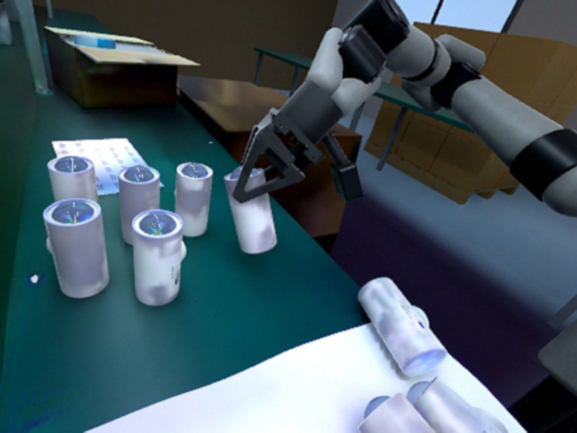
the white cylinder at (x=253, y=218) camera depth (cm):
35.4
depth reading for the cardboard box at (x=120, y=82) (cm):
78.2
the spot at (x=109, y=401) camera depth (cm):
23.5
real distance the white cylinder at (x=253, y=218) to the cardboard box at (x=120, y=82) (cm):
69.9
